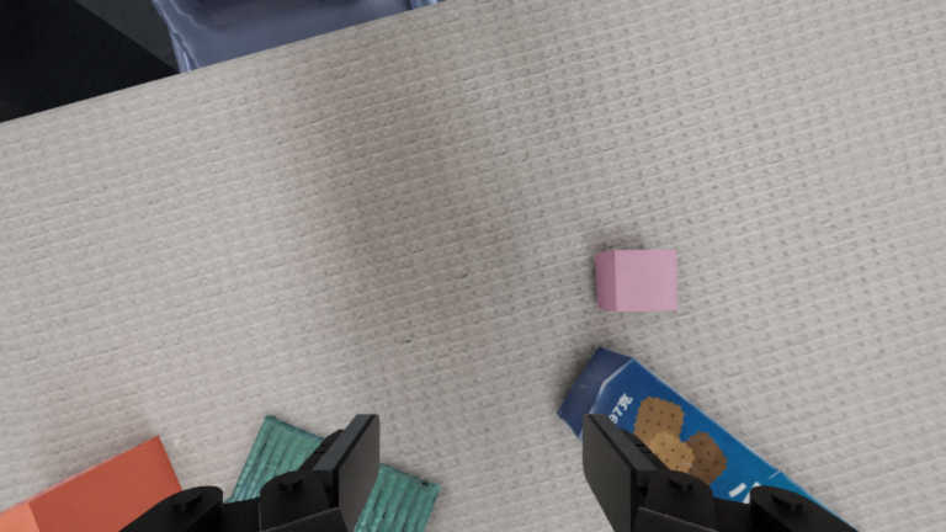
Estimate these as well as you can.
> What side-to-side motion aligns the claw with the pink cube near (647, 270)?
Around 95mm to the right.
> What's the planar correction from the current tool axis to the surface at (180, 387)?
To line the gripper up with the surface at (180, 387) in its own frame, it should move 193mm to the left and 18mm down.
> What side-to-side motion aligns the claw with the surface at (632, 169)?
Around 102mm to the right.
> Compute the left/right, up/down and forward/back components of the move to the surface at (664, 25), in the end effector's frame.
Go 125mm to the right, 222mm up and 115mm forward.
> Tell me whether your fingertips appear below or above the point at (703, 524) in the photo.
In the photo, the fingertips are above the point at (703, 524).
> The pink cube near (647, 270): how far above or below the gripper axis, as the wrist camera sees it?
Roughly 58mm up.
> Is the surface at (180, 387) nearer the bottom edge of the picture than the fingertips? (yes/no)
No.
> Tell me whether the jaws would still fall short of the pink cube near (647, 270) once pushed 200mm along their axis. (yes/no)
No.
